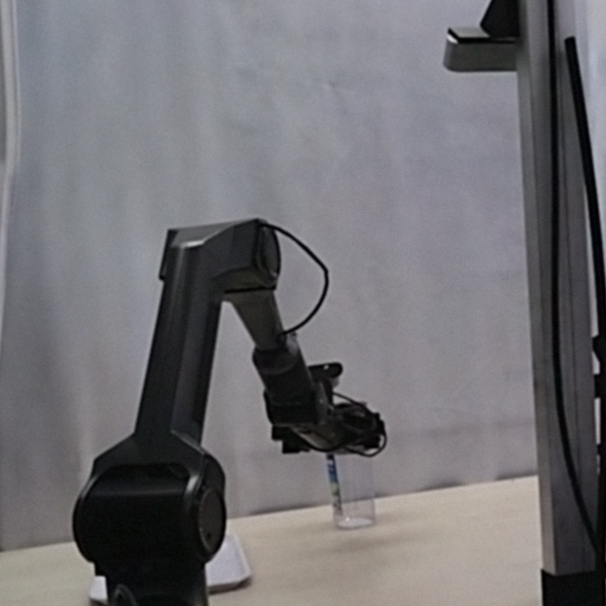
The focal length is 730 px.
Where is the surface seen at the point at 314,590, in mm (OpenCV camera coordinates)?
(14, 337, 810)

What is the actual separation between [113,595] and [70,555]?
676 millimetres

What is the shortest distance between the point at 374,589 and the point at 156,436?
0.398 m

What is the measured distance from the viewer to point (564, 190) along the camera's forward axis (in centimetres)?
53.0

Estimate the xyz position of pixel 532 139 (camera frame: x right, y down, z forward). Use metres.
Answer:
(0.163, -0.113, 0.529)

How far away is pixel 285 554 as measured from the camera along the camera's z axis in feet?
3.218

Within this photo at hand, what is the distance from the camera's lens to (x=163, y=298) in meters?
0.606

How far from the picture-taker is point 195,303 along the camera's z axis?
0.597 metres

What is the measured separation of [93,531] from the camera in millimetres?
495

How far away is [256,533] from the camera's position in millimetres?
1127

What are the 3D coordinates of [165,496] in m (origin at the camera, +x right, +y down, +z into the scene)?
(-0.094, 0.134, 0.491)

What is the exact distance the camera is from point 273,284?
0.710 metres

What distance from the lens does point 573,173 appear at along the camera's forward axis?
532 mm

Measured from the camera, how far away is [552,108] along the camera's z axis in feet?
1.714
